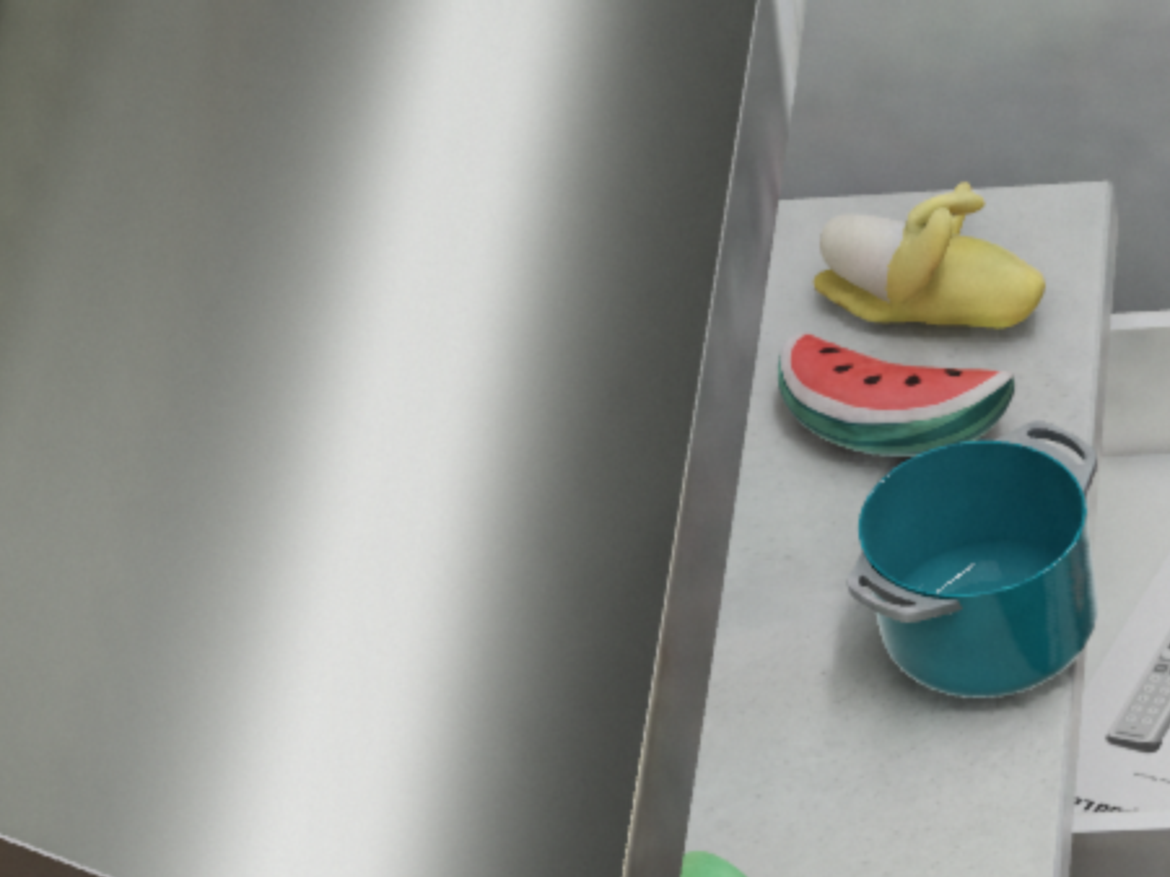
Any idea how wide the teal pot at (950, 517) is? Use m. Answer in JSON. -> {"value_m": 0.11}
